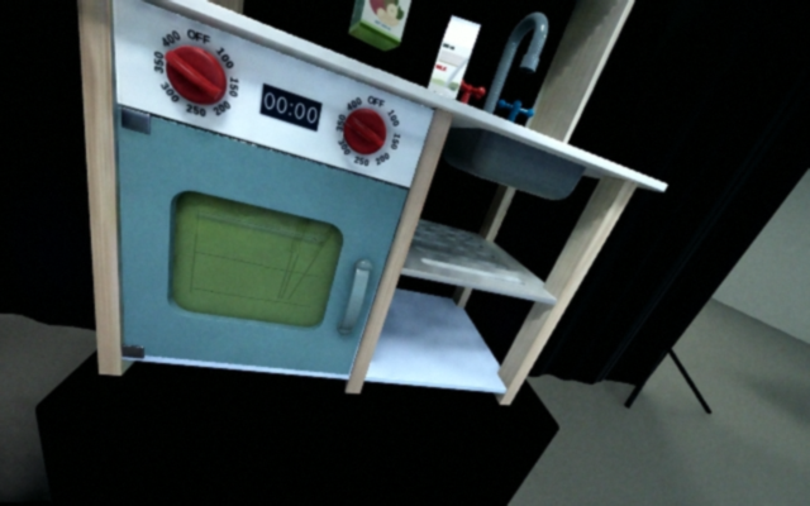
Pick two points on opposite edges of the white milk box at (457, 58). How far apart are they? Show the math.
Physical size ≈ 3.6 cm
Opposite edges: (439, 52), (468, 62)
Apparent size = √((468 - 439)² + (62 - 52)²) = 31 px
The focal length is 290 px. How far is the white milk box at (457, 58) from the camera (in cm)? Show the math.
Distance = focal length × physical size / apparent size = 290 × 3.6 / 31 = 33.7 cm
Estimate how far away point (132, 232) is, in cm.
27.0
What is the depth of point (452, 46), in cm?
34.6
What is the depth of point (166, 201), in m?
0.265
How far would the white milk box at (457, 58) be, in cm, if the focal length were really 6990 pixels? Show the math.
Distance = focal length × physical size / apparent size = 6990 × 3.6 / 31 = 811.7 cm
